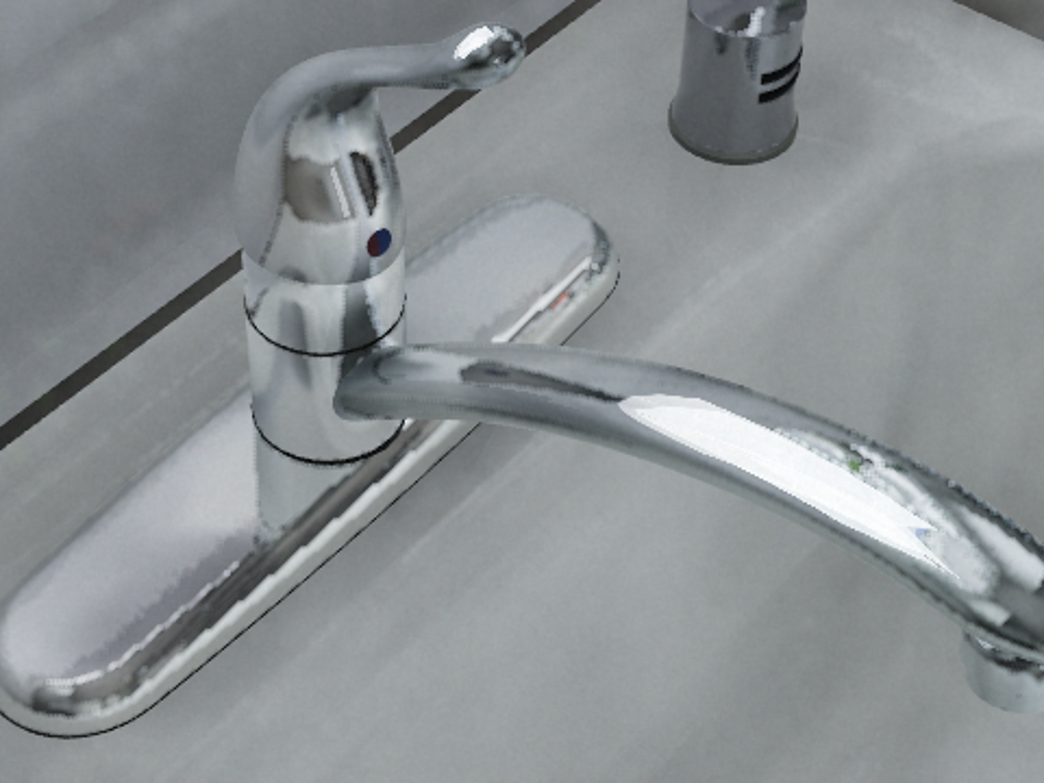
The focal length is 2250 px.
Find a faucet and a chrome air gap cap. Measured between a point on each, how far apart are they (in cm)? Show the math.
Faucet: at (57, 660), depth: about 59.1 cm
Chrome air gap cap: at (757, 85), depth: about 74.0 cm
Gap across the image: about 26.4 cm
Depth gap = 74.0 - 59.1 = 14.9 cm
Distance = sqrt(gap across the image^2 + depth gap^2) = sqrt(26.4^2 + 14.9^2) = 30.3 cm
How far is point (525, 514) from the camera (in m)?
0.66
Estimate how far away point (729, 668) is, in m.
0.81
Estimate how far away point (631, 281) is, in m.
0.72
